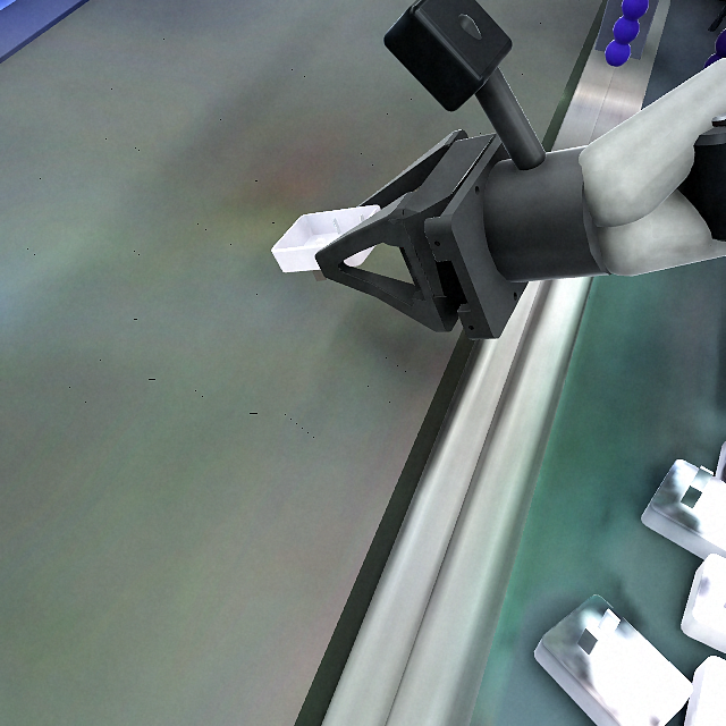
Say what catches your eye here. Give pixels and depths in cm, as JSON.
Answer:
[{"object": "plug housing", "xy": [594, 646], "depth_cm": 34.1}]

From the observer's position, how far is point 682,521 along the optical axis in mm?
393

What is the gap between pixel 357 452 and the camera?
0.434 m

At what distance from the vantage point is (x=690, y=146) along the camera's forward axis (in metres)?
0.336

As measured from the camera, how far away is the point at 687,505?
1.308 ft

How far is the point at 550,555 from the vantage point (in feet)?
1.294

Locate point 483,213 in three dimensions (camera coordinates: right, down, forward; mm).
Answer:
(53, -66, 372)

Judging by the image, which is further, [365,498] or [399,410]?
[399,410]

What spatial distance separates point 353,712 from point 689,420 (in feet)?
0.791

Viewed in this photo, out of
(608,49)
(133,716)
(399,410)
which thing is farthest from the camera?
(608,49)

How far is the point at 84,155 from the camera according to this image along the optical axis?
1.952 feet

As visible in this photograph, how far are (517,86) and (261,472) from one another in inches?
16.99

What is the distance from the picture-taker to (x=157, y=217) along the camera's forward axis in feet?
1.815

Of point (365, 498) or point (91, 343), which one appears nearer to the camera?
point (365, 498)

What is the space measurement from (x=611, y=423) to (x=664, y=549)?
0.250 feet

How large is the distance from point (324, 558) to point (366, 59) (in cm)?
47.2

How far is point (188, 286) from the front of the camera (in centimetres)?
51.0

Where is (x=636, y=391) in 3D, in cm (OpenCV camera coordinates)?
(15.2, 1.6, 46.7)
